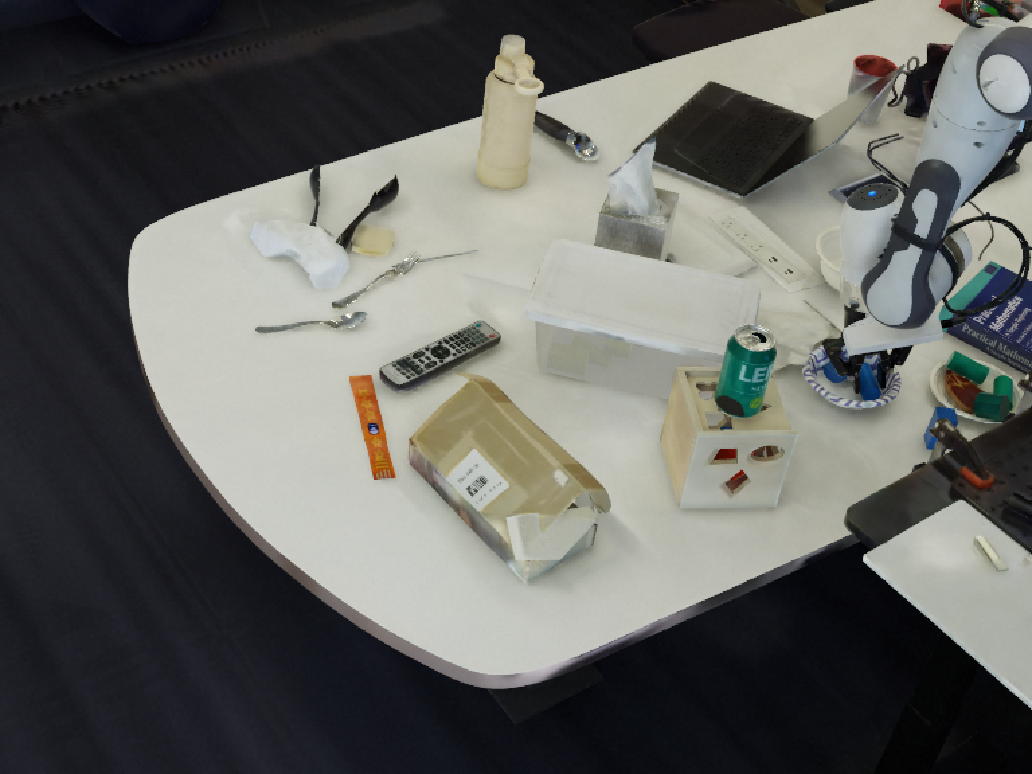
What's the actual width of the brown cardboard box near 485,481? Answer in m. Digits only. 0.16
Next: overall length of the brown cardboard box near 485,481. Answer in m. Digits only. 0.28
Camera distance of the white plate near 943,399? Answer in m. Digits only. 2.20
